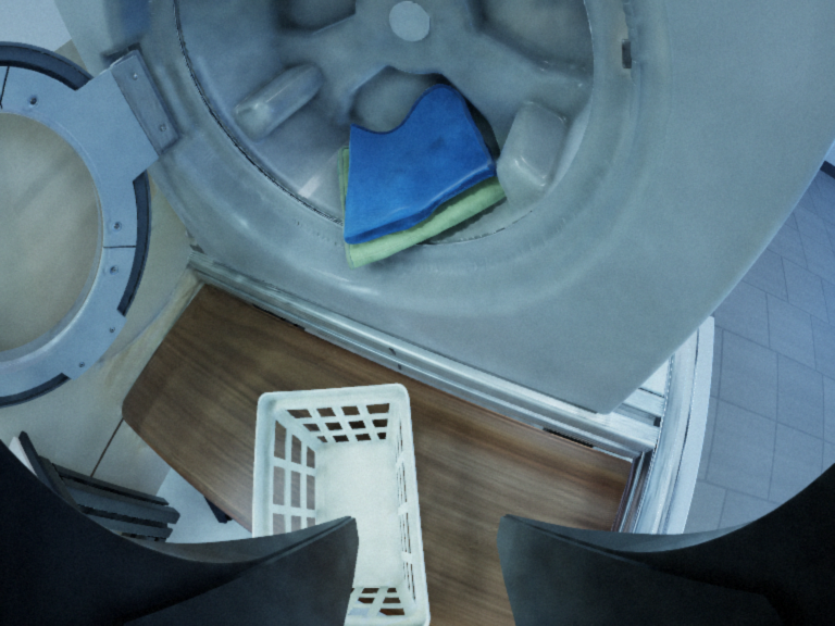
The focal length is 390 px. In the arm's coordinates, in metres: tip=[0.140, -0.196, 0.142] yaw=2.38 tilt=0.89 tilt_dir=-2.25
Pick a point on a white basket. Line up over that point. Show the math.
White basket: at (361, 465)
Going straight down, the gripper lands at: (445, 529)
Gap right in the image ≈ -0.061 m
Gap up in the image ≈ 0.047 m
Image right, in the arm's axes = (cos(yaw), sin(yaw)) = (cos(2.38), sin(2.38)) = (-0.724, 0.690)
Image up, in the arm's axes = (-sin(yaw), cos(yaw)) = (-0.690, -0.724)
Move = gap right × image right + gap up × image up = -0.061 × (-0.724, 0.690) + 0.047 × (-0.690, -0.724) = (0.012, -0.076) m
Target = tip + move = (0.140, -0.196) + (0.012, -0.076) = (0.152, -0.272) m
Length of the move = √(0.012² + (-0.076)²) = 0.077 m
Lined up to begin with (within 0.02 m)? 0.077 ≥ 0.02, so no
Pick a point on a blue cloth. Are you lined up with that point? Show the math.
Blue cloth: at (455, 159)
Going straight down, the gripper lands at: (445, 529)
Gap right in the image ≈ 0.016 m
Gap up in the image ≈ 0.203 m
Image right, in the arm's axes = (cos(yaw), sin(yaw)) = (cos(2.38), sin(2.38)) = (-0.724, 0.690)
Image up, in the arm's axes = (-sin(yaw), cos(yaw)) = (-0.690, -0.724)
Move = gap right × image right + gap up × image up = 0.016 × (-0.724, 0.690) + 0.203 × (-0.690, -0.724) = (-0.152, -0.136) m
Target = tip + move = (0.140, -0.196) + (-0.152, -0.136) = (-0.012, -0.332) m
Length of the move = √((-0.152)² + (-0.136)²) = 0.204 m
Lined up (within 0.02 m)? 0.204 ≥ 0.02, so no
